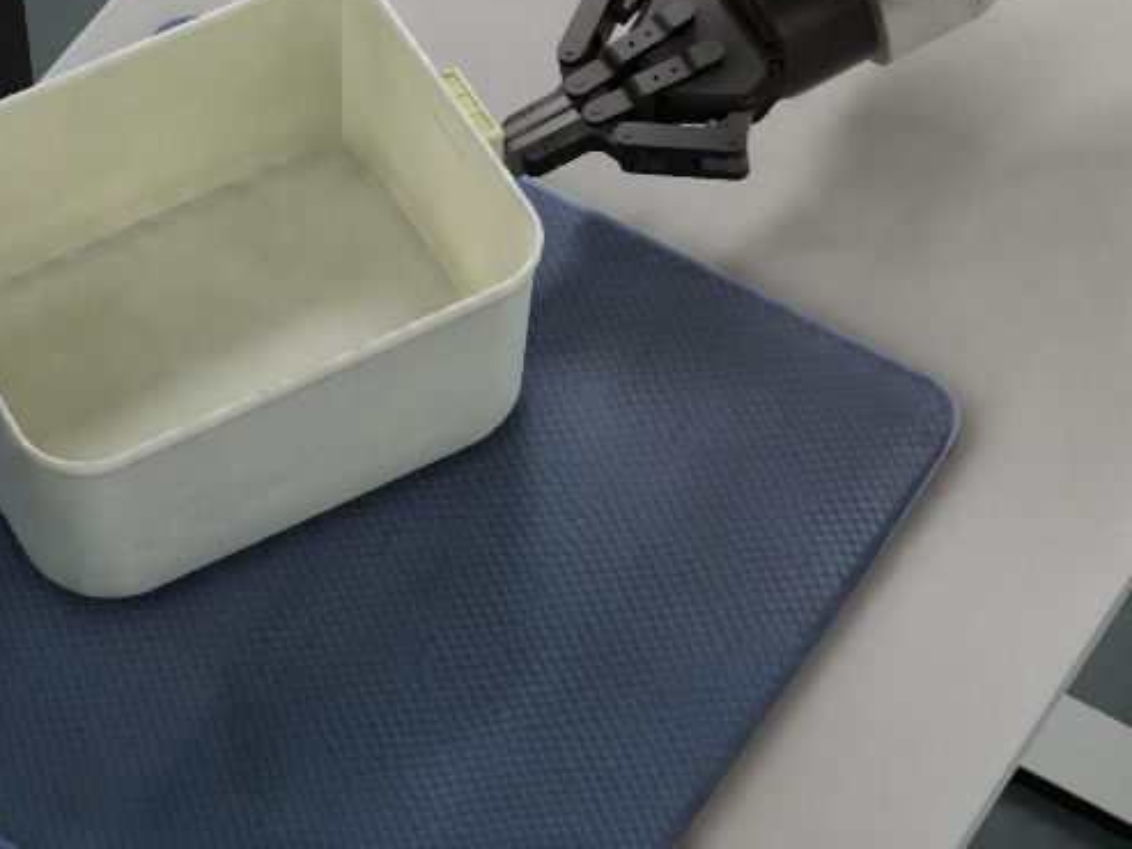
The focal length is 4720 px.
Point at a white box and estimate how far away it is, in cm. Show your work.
Position in the image: (143, 262)
Opposite edges: (123, 48), (323, 511)
Size in the image = sqrt((323 - 123)^2 + (511 - 48)^2) = 504 px
True size ≈ 22.3 cm
Depth = focal length * true size / size in the image = 4720 * 22.3 / 504 = 208.8 cm
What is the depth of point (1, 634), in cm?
203.9
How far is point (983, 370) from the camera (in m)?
2.14
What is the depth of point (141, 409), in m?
2.10
